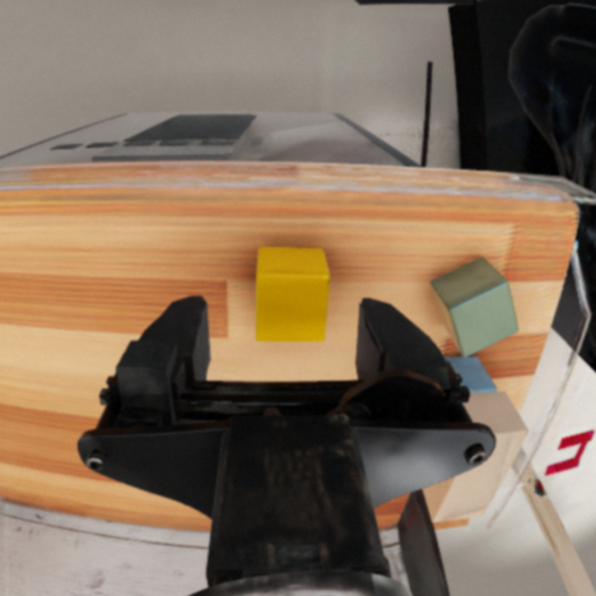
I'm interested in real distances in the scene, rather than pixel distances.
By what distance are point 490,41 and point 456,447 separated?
1.912ft

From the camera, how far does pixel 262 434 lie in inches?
3.69

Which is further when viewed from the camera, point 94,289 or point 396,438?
point 94,289

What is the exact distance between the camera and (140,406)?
110 millimetres

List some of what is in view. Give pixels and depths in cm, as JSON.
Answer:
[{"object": "green block", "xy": [488, 305], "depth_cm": 18.3}, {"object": "yellow block", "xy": [302, 311], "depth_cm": 18.1}]

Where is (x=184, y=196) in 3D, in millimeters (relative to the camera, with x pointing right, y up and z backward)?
(-48, 42, -185)

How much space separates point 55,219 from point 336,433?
162 millimetres

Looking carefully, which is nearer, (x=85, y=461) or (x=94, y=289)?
(x=85, y=461)

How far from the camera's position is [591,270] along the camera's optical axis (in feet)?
1.171

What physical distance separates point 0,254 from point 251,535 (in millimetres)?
194

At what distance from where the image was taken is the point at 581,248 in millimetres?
372

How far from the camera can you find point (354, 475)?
8.3 centimetres

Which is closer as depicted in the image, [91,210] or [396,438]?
[396,438]

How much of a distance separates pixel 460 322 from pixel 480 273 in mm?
25

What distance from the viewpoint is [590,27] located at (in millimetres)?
261

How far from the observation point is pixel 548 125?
38.4cm

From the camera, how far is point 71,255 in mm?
194

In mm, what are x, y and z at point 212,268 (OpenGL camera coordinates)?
(-38, 13, -201)
